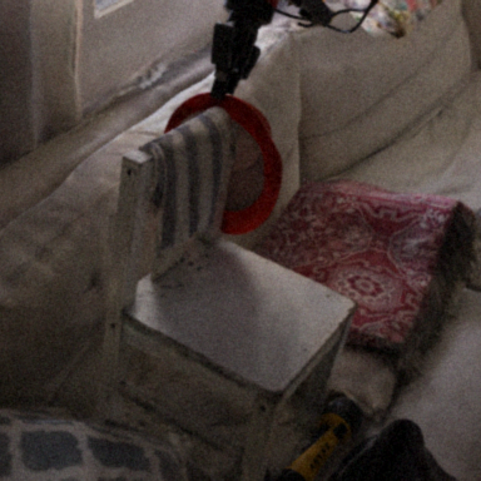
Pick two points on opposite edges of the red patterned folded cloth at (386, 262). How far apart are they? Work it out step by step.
True size ≈ 38.9 cm
Endpoints: (288, 203), (456, 304)
Size in the image = √((456 − 288)² + (304 − 203)²) = 196 px
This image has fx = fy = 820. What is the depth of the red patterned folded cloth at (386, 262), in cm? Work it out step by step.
Depth = focal length × true size / size in the image = 820 × 38.9 / 196 = 162.7 cm
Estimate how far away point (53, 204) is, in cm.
129.0
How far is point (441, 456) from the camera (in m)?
1.300
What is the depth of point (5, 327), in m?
1.145
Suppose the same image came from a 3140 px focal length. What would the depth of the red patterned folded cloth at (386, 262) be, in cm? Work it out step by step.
Depth = focal length × true size / size in the image = 3140 × 38.9 / 196 = 623.2 cm
